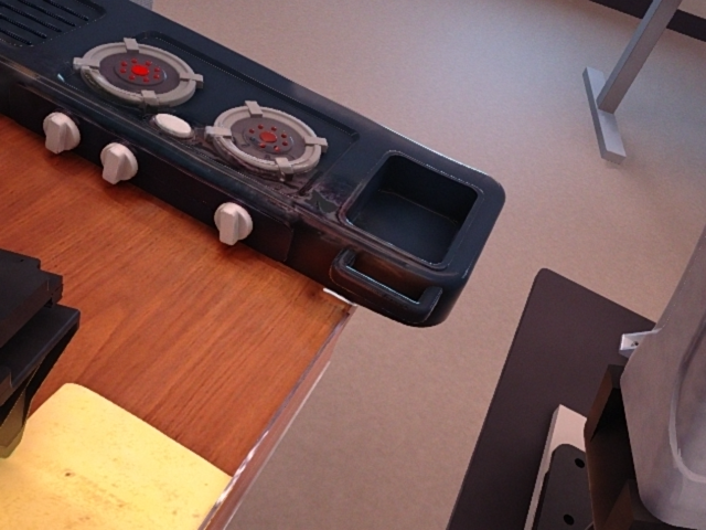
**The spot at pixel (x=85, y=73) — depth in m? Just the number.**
0.509

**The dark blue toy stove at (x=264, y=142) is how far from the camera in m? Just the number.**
0.511

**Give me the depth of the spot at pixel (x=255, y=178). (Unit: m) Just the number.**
0.487

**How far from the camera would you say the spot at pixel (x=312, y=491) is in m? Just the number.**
1.184

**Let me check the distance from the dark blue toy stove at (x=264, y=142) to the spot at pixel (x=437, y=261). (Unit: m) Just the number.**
0.151

